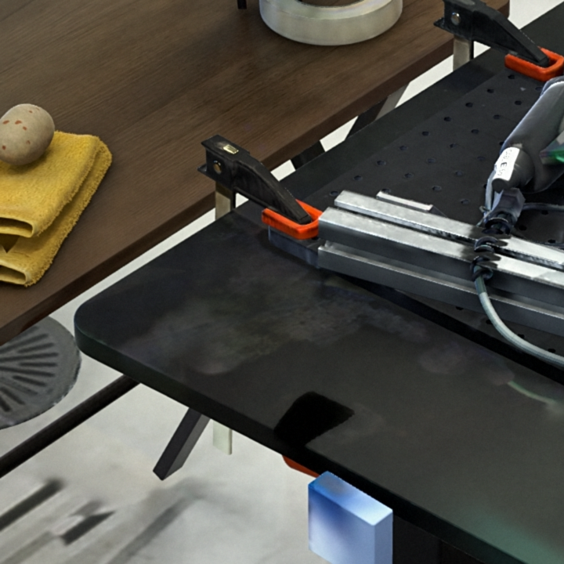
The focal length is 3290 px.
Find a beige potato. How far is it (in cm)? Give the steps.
Position in the image: (27, 137)
Opposite edges: (27, 104), (27, 163)
Span in the image = 163 − 104 = 59 px
Actual span ≈ 4.5 cm
Distance = focal length × actual span / span in the image = 3290 × 4.5 / 59 = 250.9 cm
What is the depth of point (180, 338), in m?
2.142
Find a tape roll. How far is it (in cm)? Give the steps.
Position in the image: (285, 22)
Opposite edges: (264, 22), (395, 22)
Span in the image = 395 − 264 = 131 px
Actual span ≈ 10.3 cm
Distance = focal length × actual span / span in the image = 3290 × 10.3 / 131 = 258.7 cm
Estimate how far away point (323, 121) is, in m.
2.486
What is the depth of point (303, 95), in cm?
251.4
